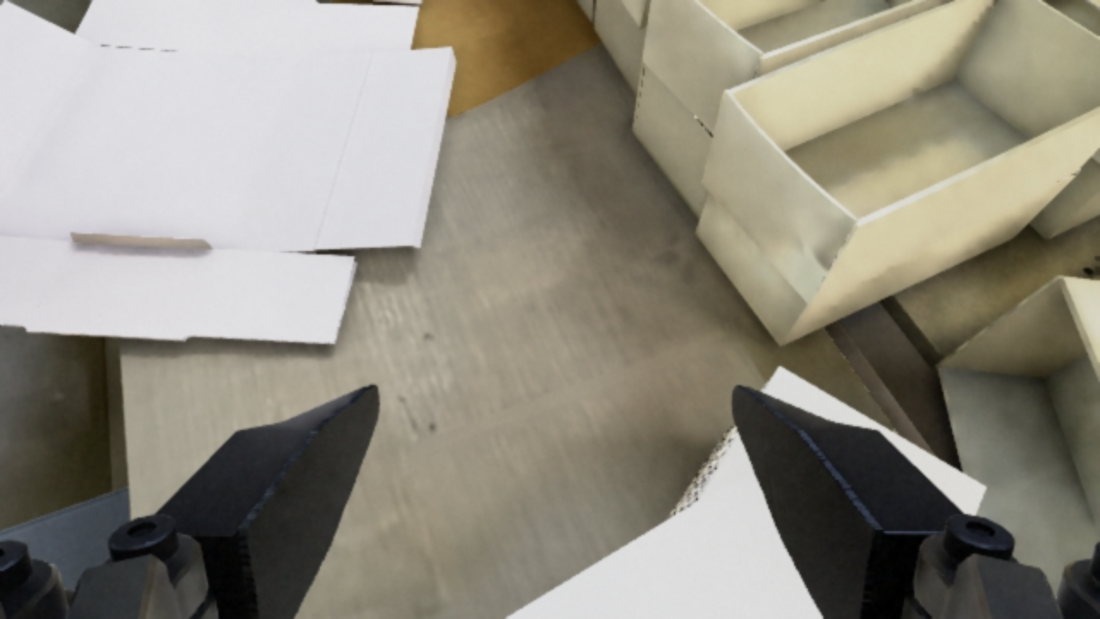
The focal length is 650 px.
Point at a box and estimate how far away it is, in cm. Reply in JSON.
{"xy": [980, 71], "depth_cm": 32.0}
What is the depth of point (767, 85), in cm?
26.6
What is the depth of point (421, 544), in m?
0.270
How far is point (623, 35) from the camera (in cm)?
39.8
